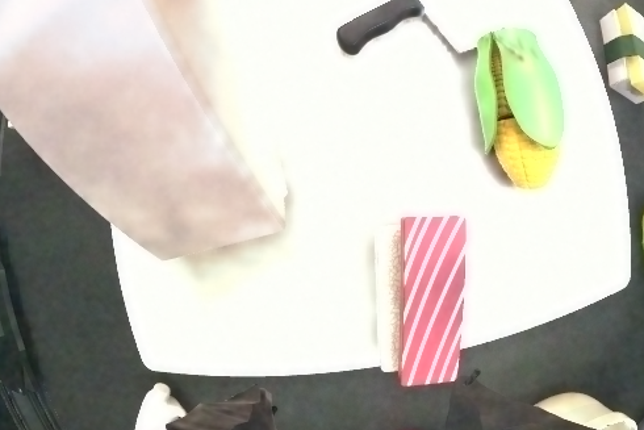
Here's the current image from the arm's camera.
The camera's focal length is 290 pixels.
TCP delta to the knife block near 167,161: 6.1cm to the left, 6.8cm up, 1.1cm forward
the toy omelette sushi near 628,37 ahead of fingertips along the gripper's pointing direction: 5.5cm
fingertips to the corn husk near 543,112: 7.9cm to the right, 9.5cm up, 3.8cm forward
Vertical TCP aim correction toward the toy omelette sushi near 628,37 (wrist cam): up
